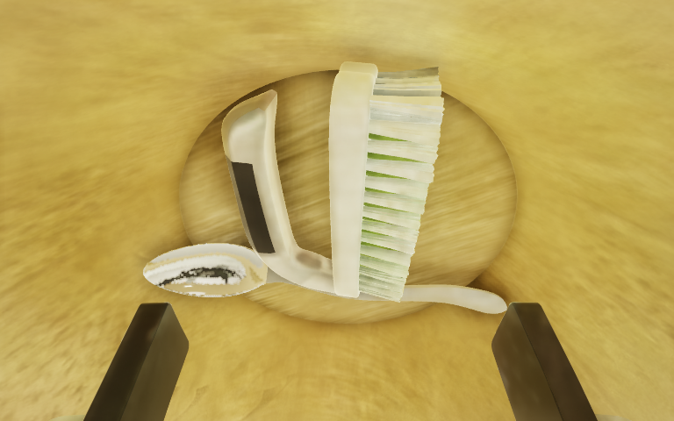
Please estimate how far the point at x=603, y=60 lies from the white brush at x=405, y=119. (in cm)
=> ~4.3 cm
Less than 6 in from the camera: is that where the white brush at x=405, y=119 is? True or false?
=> True
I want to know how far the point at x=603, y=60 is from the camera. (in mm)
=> ~80 mm
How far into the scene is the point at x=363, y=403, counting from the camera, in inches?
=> ~8.6 in
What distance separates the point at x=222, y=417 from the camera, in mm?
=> ~199 mm
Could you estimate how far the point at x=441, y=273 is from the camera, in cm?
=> ~20.1 cm
